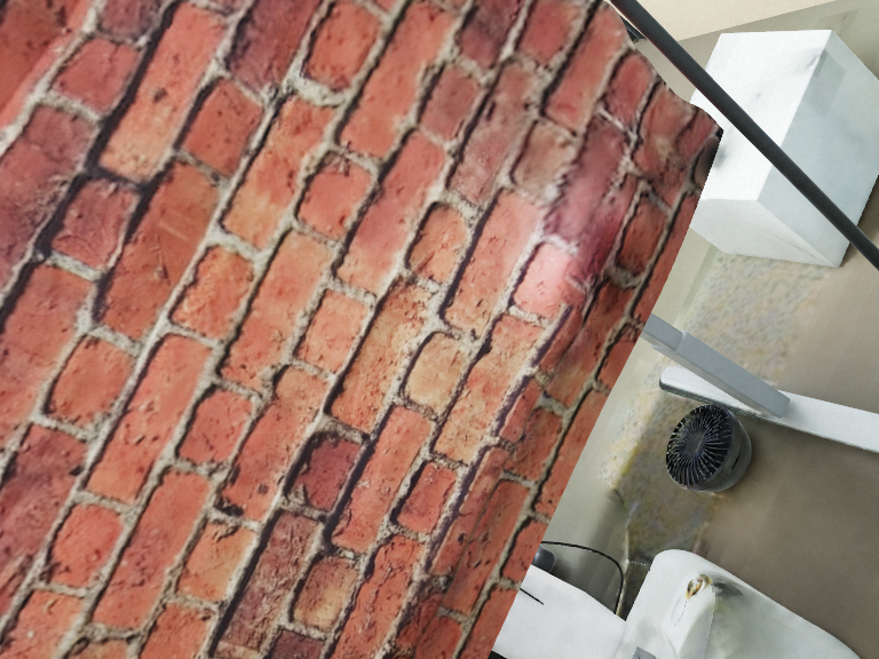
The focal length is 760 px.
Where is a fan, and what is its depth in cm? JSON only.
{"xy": [699, 450], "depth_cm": 173.0}
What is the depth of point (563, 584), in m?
1.910
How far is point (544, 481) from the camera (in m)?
1.017
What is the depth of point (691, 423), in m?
1.791
